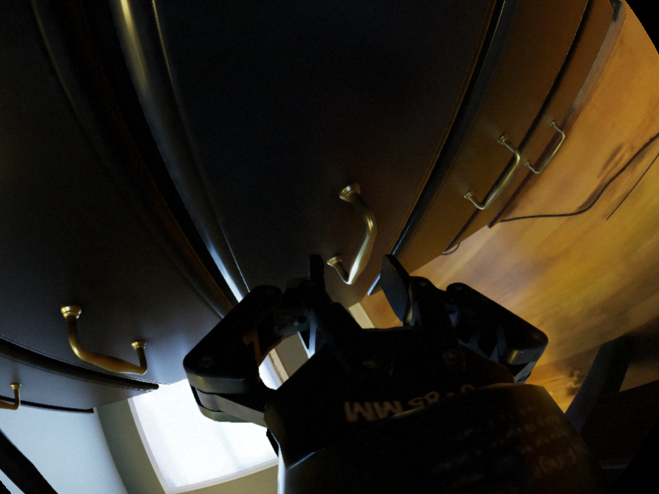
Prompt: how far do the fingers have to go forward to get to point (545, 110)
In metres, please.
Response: 0.121

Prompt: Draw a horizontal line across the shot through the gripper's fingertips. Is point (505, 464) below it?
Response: yes

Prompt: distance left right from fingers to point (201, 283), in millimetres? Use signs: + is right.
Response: -103

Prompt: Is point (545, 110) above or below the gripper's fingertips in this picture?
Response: above

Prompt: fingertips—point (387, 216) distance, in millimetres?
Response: 93

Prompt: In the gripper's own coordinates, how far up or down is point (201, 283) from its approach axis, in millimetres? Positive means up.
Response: -18

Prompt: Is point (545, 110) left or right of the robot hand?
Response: right

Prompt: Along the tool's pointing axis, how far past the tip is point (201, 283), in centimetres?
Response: 1.1

